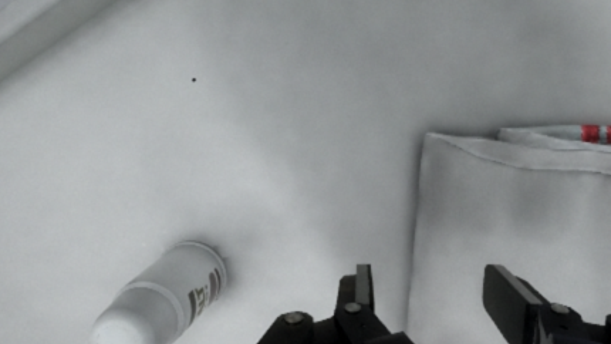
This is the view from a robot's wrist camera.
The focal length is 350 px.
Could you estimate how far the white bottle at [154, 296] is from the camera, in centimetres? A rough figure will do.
18 centimetres
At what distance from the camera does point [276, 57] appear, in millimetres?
206 millimetres
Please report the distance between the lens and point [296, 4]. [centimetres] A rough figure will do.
20 centimetres
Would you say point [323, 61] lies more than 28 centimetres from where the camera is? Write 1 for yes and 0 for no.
0
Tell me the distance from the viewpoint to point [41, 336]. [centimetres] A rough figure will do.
26 centimetres
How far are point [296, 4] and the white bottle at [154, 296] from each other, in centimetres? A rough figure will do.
17 centimetres
